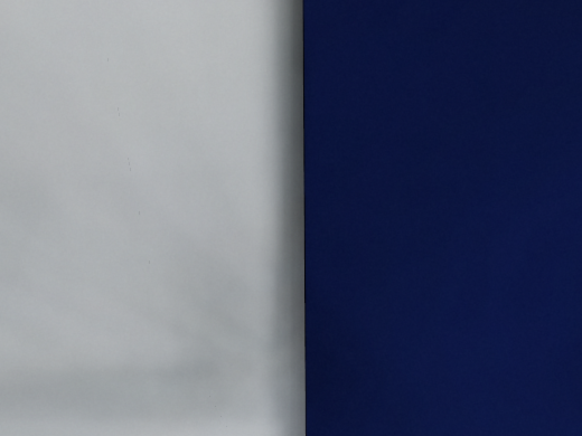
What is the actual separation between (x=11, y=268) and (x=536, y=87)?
7.2cm

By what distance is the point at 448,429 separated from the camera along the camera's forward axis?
0.625ft

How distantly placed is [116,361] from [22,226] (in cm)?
2.5

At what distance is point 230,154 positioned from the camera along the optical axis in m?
0.17

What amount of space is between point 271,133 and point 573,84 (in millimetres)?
37

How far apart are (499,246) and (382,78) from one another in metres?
0.03

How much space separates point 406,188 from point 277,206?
0.02 m

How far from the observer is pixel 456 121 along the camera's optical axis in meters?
0.16

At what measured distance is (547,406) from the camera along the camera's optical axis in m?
0.19

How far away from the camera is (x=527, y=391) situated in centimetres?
18.7

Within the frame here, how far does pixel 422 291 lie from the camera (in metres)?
0.18

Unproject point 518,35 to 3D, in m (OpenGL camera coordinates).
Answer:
(0.026, 0.021, -0.156)

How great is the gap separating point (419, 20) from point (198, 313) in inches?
2.10

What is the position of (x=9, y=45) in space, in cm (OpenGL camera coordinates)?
(-3.4, 2.1, -16.0)

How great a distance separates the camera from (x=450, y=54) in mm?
157

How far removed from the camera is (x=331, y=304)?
0.18 m

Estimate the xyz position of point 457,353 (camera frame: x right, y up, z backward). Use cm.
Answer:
(2.2, -1.8, -18.3)

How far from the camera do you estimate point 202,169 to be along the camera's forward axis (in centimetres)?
17.0
